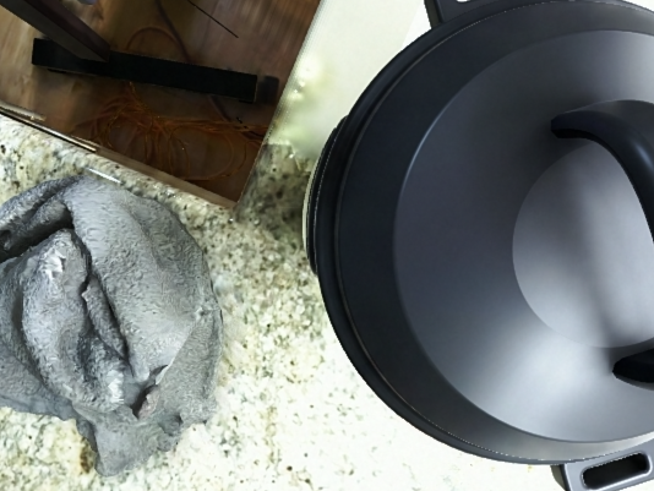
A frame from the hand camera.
Question: Estimate the true distance between the gray towel @ (x=69, y=294) and pixel (x=63, y=464). Answer in m. Return JSON.
Answer: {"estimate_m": 0.224}

Question: Camera-to-gray towel @ (x=69, y=294) range (m)? Return JSON.
Answer: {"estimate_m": 0.360}

Question: Along the viewing direction, how far away is pixel (x=458, y=285) (m)? Return JSON.
Answer: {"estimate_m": 0.209}

